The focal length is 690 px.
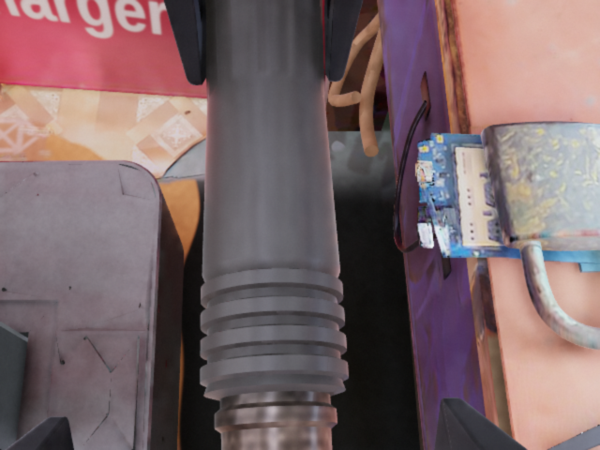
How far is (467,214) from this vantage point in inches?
9.27

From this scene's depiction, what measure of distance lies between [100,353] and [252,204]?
57.1 cm

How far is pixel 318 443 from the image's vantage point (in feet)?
0.456

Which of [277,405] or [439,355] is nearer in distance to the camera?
[277,405]

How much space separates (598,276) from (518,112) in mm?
66

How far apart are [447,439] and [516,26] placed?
210 mm

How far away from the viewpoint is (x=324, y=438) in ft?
0.463

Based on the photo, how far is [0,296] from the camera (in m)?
0.688

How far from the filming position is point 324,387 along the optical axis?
0.463 ft

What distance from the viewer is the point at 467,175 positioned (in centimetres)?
24.1

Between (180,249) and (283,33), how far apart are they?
726mm

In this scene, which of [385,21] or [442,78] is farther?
[385,21]

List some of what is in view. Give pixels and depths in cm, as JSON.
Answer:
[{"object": "weathered padlock", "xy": [527, 199], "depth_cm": 22.2}, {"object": "dark grey tool handle", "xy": [264, 151], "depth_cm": 15.3}]

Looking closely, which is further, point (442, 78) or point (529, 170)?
point (442, 78)

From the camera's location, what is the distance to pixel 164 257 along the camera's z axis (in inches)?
29.27

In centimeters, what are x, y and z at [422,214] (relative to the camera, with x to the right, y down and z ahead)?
(4.2, -0.4, 23.6)

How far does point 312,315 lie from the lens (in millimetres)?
143

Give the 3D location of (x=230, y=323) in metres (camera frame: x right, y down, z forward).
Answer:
(-0.015, 0.021, 0.143)
